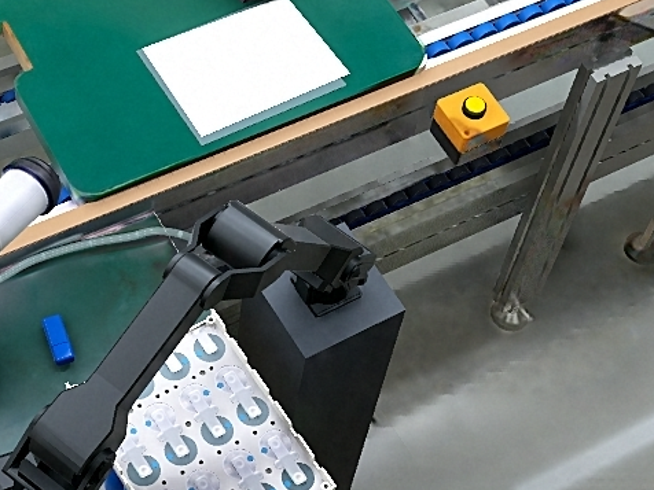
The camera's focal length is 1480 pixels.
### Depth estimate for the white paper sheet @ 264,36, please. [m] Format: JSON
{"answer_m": 1.90}

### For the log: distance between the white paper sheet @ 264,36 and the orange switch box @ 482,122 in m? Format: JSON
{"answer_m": 0.30}

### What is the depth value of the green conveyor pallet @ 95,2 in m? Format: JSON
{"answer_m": 1.90}

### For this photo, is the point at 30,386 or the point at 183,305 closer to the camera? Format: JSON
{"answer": "point at 183,305"}

